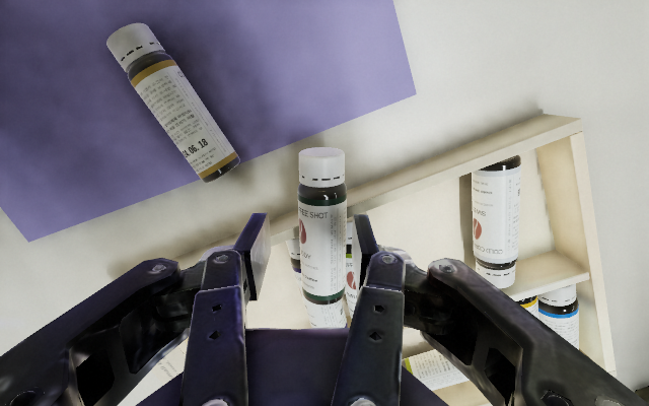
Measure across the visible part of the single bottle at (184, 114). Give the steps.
True span: about 2.3 cm
Endpoints: (164, 128), (202, 102)
Span in the image = sqrt((202 - 164)^2 + (128 - 102)^2) = 46 px
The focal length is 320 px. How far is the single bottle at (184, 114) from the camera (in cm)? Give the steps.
Distance = focal length * true span / span in the image = 320 * 2.3 / 46 = 16.0 cm
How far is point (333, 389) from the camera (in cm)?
6.5
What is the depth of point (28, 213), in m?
0.202
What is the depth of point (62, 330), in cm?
7.7
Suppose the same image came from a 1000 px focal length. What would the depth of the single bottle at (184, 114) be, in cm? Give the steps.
Distance = focal length * true span / span in the image = 1000 * 2.3 / 46 = 50.0 cm
